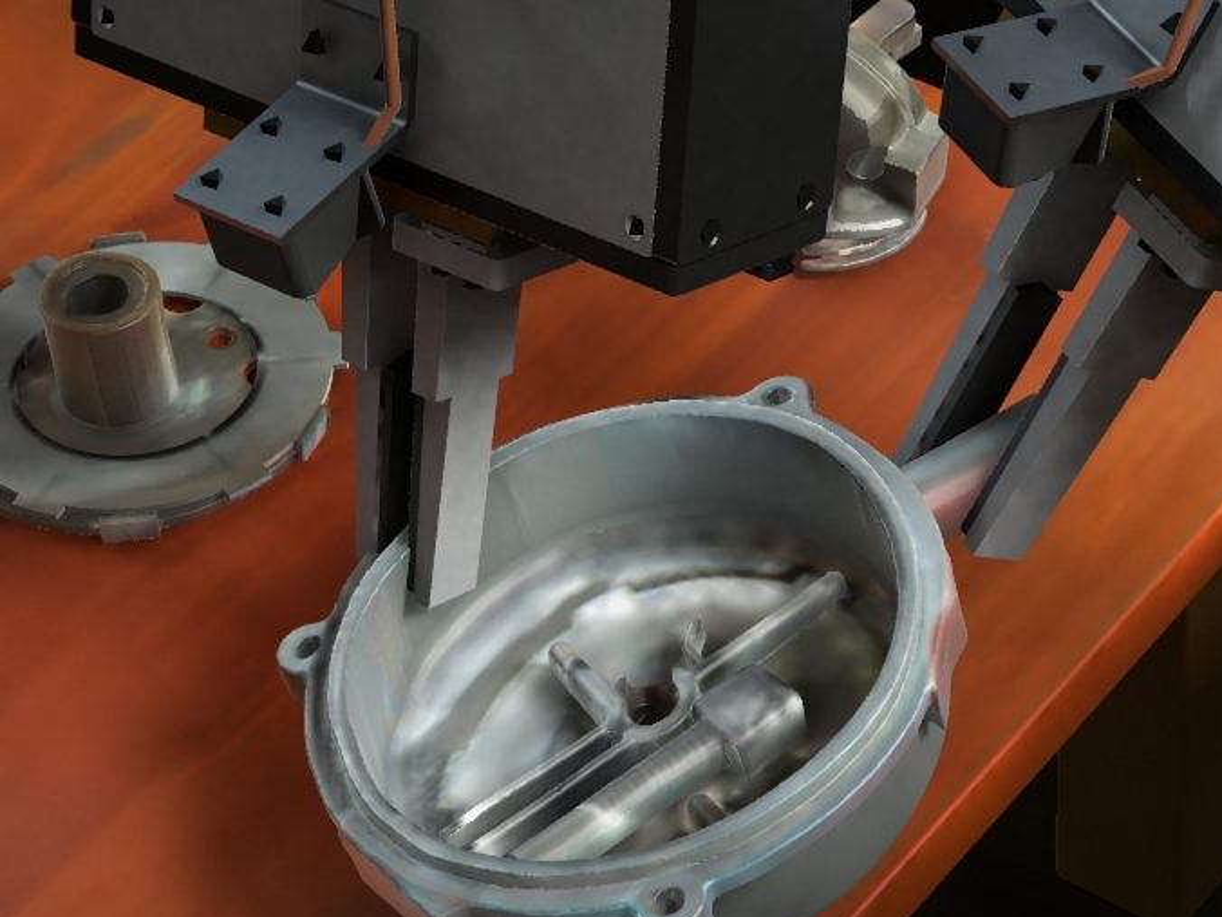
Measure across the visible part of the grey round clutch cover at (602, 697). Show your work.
Physical span ≈ 12.7 cm
Edge pixels: (305, 750), (966, 634)
Apparent span = √((966 − 305)² + (750 − 634)²) = 671 px
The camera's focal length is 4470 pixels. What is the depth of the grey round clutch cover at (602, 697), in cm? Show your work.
Depth = focal length × physical span / apparent span = 4470 × 12.7 / 671 = 84.6 cm
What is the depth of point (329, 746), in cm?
83.9
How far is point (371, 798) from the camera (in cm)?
82.4
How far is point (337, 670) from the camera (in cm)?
84.6
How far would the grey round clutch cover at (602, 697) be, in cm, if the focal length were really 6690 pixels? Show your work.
Depth = focal length × physical span / apparent span = 6690 × 12.7 / 671 = 126.6 cm
